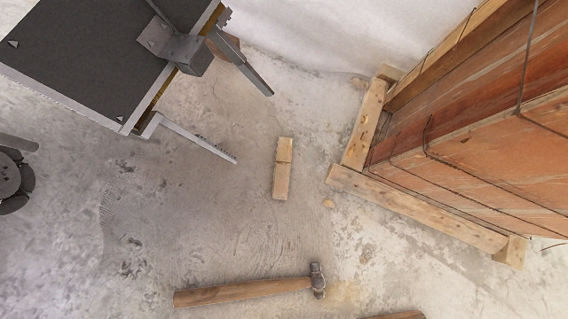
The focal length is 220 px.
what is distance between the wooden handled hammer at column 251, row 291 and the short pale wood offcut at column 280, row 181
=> Around 25.1 centimeters.
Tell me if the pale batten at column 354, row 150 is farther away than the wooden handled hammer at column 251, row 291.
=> Yes.
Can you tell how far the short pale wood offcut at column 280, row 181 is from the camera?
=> Approximately 55.0 centimeters.
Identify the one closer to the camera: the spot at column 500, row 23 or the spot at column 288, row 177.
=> The spot at column 500, row 23 sits closer.
